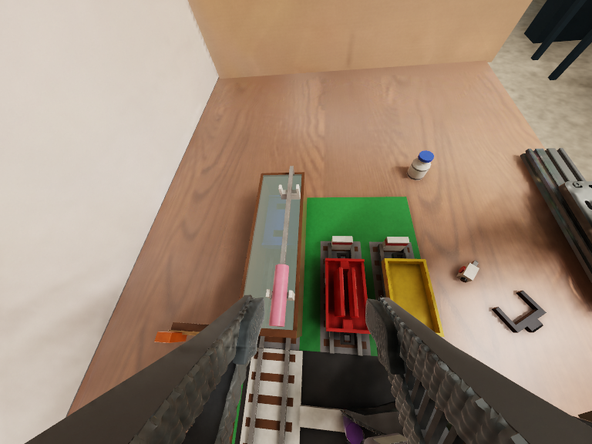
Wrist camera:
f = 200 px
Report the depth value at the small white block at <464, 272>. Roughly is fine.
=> 31 centimeters
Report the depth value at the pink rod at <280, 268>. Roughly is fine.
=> 24 centimeters
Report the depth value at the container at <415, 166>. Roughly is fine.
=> 39 centimeters
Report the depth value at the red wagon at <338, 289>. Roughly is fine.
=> 27 centimeters
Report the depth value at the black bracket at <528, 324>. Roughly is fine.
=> 28 centimeters
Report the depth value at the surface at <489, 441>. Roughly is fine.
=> 4 centimeters
